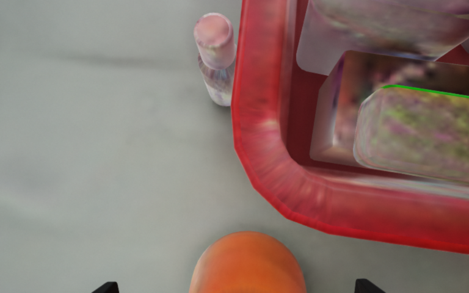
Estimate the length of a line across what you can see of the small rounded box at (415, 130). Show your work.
Physical size: about 3.0 cm
Endpoints: (409, 175), (422, 88)
Size in the image = sqrt((422 - 409)^2 + (175 - 88)^2) = 88 px
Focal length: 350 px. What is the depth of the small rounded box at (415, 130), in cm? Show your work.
Depth = focal length * physical size / size in the image = 350 * 3.0 / 88 = 11.9 cm
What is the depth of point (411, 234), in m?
0.110
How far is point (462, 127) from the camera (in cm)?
11.1
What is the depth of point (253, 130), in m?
0.118
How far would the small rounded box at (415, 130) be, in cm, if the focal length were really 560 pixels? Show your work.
Depth = focal length * physical size / size in the image = 560 * 3.0 / 88 = 19.1 cm
